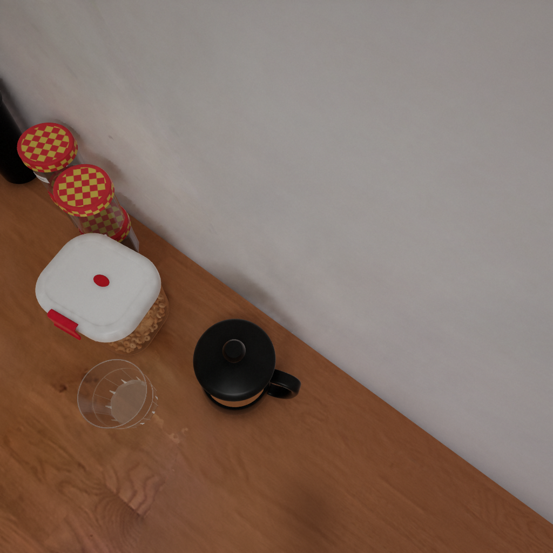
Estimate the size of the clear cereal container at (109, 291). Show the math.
Physical span ~ 18.9 cm
Endpoints: (50, 262), (161, 327)
Span in the image = sqrt((161 - 50)**2 + (327 - 262)**2) = 129 px
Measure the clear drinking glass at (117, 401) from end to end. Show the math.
Physical span ~ 8.9 cm
Endpoints: (117, 359), (117, 429)
Span in the image = 429 - 359 = 70 px
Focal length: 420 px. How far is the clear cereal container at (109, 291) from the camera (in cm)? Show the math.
Distance from the camera = focal length * physical span / span in the image = 420 * 18.9 / 129 = 61.5 cm
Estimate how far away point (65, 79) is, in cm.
50.4
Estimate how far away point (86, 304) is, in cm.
57.0
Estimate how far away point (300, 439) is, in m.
0.659
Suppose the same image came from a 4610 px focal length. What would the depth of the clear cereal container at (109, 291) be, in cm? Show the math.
Distance from the camera = focal length * physical span / span in the image = 4610 * 18.9 / 129 = 675.4 cm
